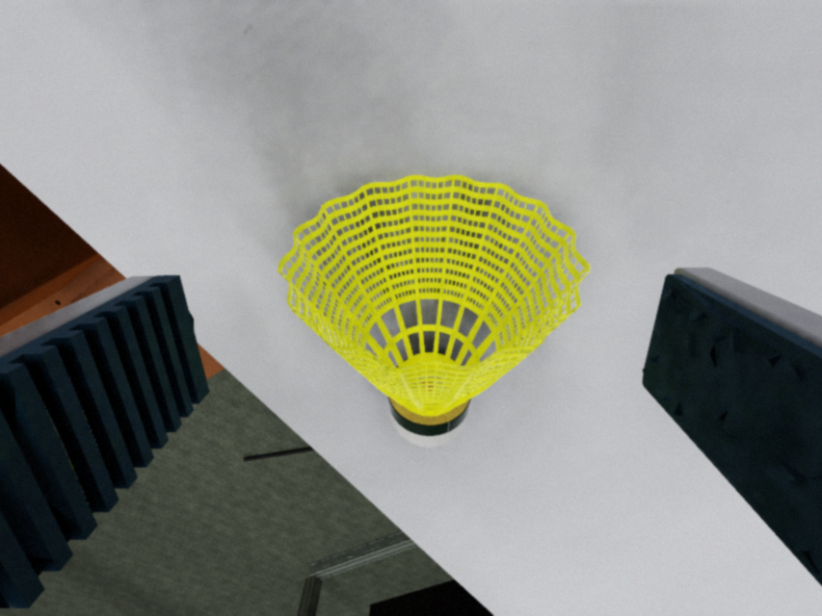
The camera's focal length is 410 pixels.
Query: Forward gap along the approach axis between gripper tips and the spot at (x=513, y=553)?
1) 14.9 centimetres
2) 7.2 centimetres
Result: 2
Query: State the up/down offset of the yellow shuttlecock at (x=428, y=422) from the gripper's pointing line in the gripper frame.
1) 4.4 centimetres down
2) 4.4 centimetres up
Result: 1
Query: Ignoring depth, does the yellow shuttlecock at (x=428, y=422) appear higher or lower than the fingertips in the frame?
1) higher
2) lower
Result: 2
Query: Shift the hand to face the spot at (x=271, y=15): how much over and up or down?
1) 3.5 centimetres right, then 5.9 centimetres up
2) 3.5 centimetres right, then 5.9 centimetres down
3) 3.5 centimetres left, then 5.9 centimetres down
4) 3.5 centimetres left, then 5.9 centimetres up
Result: 4
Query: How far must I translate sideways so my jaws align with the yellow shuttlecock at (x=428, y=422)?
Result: 0.3 centimetres right.
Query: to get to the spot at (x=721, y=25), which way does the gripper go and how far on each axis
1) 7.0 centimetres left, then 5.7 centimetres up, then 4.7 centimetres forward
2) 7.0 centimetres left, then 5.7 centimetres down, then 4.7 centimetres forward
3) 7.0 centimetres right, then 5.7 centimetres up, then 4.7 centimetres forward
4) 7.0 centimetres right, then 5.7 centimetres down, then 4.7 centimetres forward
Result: 3
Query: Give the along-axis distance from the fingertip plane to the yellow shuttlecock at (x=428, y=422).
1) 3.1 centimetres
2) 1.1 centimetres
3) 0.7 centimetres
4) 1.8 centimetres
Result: 1
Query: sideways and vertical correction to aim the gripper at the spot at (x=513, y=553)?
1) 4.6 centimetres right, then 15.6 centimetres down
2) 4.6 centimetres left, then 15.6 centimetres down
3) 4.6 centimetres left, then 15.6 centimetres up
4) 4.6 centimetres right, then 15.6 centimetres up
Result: 1
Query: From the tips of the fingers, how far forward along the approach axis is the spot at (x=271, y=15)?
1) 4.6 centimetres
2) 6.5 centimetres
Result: 1
